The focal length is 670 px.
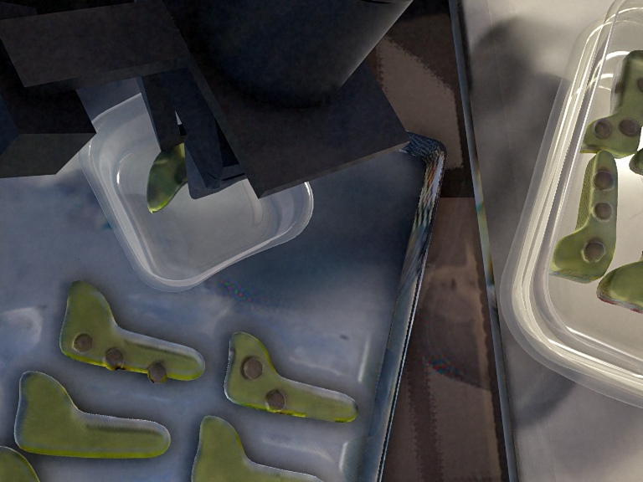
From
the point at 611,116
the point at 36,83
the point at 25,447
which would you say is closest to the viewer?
the point at 36,83

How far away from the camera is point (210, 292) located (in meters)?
0.34

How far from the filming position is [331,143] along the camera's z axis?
226 millimetres

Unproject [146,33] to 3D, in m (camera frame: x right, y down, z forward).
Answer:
(-0.050, -0.059, 0.191)

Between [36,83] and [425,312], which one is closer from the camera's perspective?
[36,83]

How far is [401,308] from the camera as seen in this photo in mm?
346

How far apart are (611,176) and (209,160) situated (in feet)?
0.65

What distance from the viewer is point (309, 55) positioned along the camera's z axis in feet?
0.65

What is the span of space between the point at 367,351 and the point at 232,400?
0.07 meters

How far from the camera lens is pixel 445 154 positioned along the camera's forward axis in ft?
1.18

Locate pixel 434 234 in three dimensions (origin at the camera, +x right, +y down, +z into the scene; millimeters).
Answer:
(61, -3, 368)

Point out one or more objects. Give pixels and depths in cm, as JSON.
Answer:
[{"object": "green cookie", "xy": [38, 423], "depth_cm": 30.4}]

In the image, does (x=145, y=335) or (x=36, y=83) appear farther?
(x=145, y=335)

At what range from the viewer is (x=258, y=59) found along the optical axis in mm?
203

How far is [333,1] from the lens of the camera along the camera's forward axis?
178 millimetres

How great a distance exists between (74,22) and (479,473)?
280 mm

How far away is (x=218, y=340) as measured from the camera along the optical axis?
334mm

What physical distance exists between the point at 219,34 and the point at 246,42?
1.1cm
